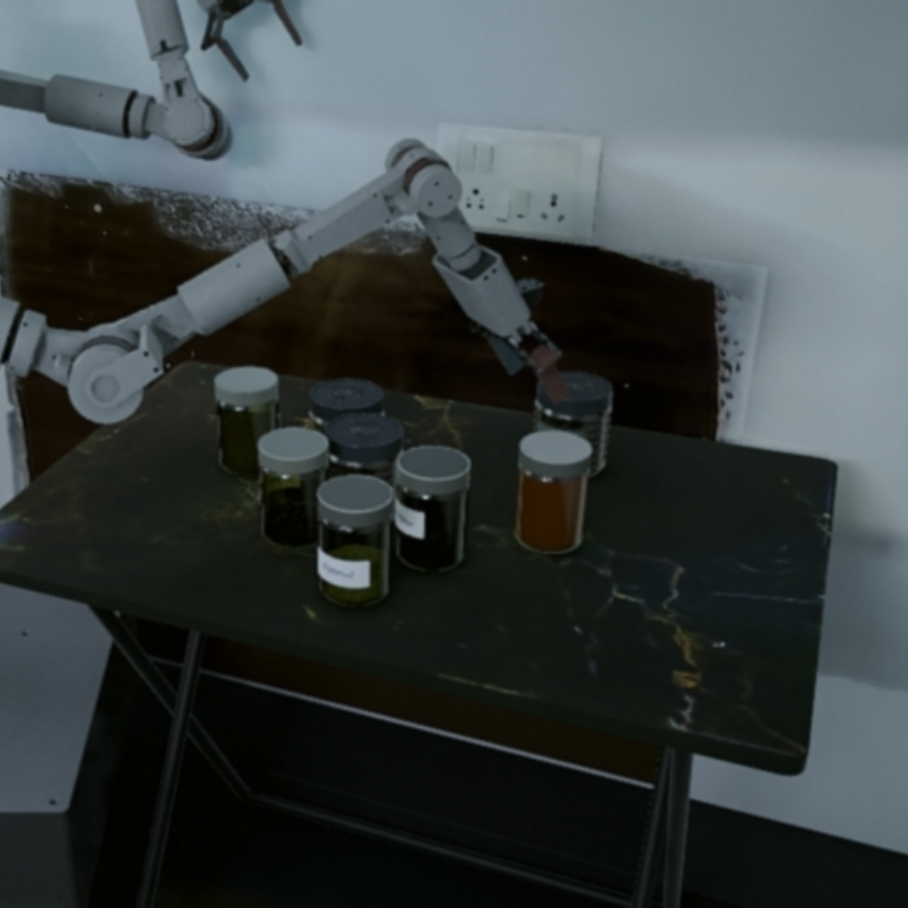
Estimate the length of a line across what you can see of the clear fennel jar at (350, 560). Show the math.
Actual size ≈ 7.5 cm
Edges: (318, 560), (392, 560)
Size in the image = 392 − 318 = 74 px
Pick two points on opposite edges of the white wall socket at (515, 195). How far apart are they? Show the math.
Actual size ≈ 14.2 cm
Edges: (511, 234), (522, 131)
Size in the image = √((522 − 511)² + (234 − 131)²) = 104 px
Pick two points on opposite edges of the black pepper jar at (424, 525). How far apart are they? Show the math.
Actual size ≈ 7.6 cm
Edges: (395, 525), (468, 527)
Size in the image = √((468 − 395)² + (527 − 525)²) = 73 px
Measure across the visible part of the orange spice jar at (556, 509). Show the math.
Actual size ≈ 7.6 cm
Edges: (515, 506), (586, 512)
Size in the image = √((586 − 515)² + (512 − 506)²) = 71 px
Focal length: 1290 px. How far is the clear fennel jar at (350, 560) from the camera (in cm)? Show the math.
Distance from the camera = focal length × actual size ÷ size in the image = 1290 × 7.5 ÷ 74 = 130.7 cm
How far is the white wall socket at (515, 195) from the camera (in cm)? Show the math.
Distance from the camera = focal length × actual size ÷ size in the image = 1290 × 14.2 ÷ 104 = 176.1 cm
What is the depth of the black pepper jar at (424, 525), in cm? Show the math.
Distance from the camera = focal length × actual size ÷ size in the image = 1290 × 7.6 ÷ 73 = 134.3 cm
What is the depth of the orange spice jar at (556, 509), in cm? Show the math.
Distance from the camera = focal length × actual size ÷ size in the image = 1290 × 7.6 ÷ 71 = 138.1 cm
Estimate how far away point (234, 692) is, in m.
2.33
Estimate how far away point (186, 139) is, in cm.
167.0
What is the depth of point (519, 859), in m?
2.01
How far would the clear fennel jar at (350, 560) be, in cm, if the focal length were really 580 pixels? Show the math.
Distance from the camera = focal length × actual size ÷ size in the image = 580 × 7.5 ÷ 74 = 58.8 cm
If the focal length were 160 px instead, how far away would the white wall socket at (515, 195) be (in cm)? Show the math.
Distance from the camera = focal length × actual size ÷ size in the image = 160 × 14.2 ÷ 104 = 21.8 cm
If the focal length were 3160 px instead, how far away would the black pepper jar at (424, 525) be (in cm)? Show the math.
Distance from the camera = focal length × actual size ÷ size in the image = 3160 × 7.6 ÷ 73 = 329.0 cm
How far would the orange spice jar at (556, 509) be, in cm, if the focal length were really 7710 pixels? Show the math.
Distance from the camera = focal length × actual size ÷ size in the image = 7710 × 7.6 ÷ 71 = 825.3 cm
